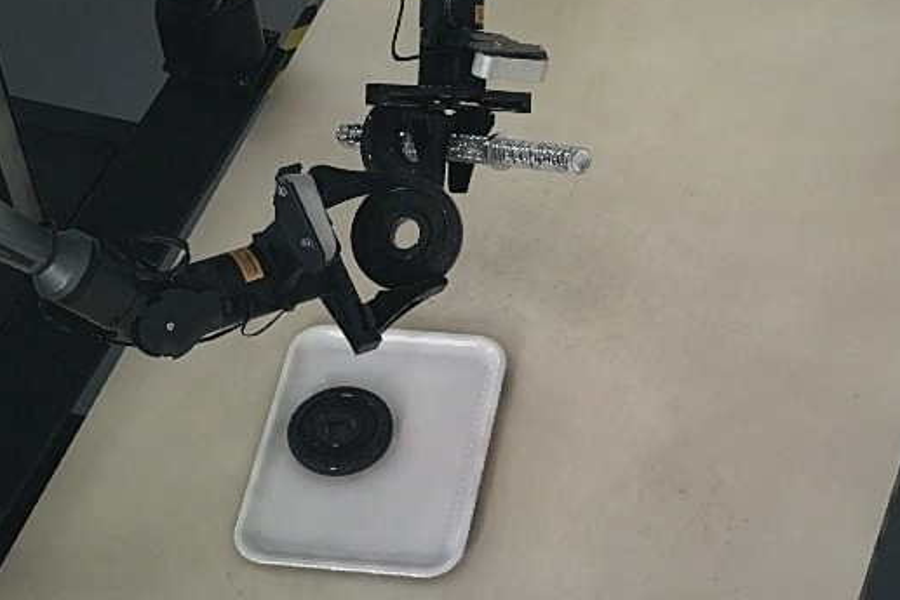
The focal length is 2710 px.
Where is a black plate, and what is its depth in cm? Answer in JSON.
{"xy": [373, 258], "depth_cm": 221.7}
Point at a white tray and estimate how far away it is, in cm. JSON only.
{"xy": [371, 510], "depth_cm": 230.0}
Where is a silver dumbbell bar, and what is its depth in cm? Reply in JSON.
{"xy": [505, 150], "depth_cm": 230.3}
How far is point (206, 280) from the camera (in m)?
2.106
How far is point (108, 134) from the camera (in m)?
2.613
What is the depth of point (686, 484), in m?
2.305
